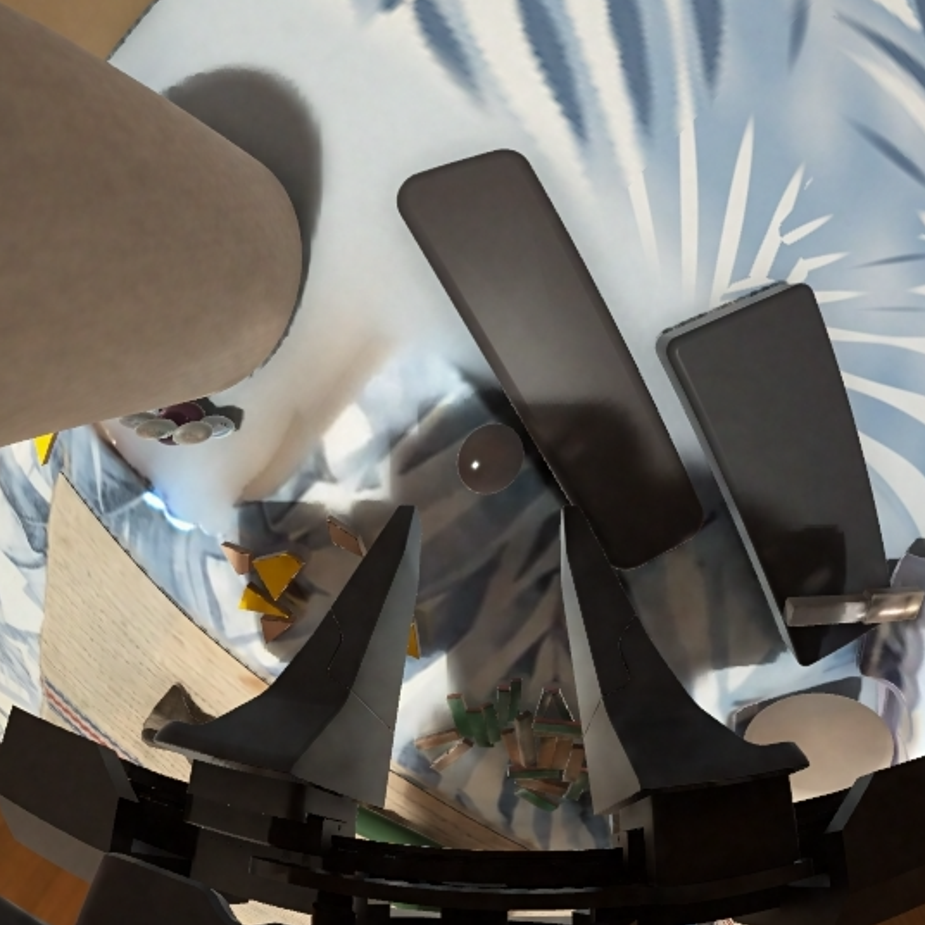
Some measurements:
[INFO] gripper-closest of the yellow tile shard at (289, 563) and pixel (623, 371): pixel (623, 371)
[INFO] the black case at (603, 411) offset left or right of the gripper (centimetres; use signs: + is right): 3.0
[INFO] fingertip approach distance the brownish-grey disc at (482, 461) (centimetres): 2.6
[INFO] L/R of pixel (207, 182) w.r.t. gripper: left
